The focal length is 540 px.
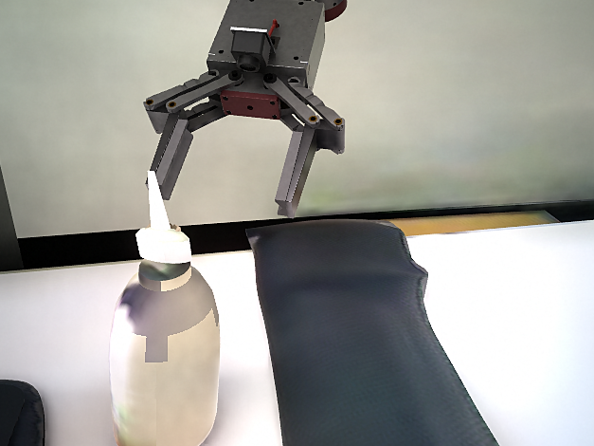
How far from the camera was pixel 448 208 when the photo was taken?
2064 millimetres

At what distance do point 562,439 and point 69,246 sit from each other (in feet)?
5.587

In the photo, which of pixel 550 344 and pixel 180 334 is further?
pixel 550 344

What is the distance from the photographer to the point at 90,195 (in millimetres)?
1724

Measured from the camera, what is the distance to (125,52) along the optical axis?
1552 mm

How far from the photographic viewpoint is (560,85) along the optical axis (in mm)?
1942

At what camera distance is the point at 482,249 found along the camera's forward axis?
0.550 m

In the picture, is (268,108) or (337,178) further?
(337,178)

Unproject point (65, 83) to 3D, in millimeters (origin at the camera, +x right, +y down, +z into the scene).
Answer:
(-667, -403, 1552)

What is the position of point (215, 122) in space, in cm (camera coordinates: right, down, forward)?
(-25.9, -31.7, 170.9)

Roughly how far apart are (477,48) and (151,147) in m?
1.119

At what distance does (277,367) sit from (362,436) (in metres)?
0.088

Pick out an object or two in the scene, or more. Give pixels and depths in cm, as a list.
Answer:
- cream container [151,381]: 27.4 cm

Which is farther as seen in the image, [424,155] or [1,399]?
[424,155]

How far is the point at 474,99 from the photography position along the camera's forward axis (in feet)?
6.185

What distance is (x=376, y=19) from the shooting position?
1.677 meters

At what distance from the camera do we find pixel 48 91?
1.552 m

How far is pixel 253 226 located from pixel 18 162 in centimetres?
76.6
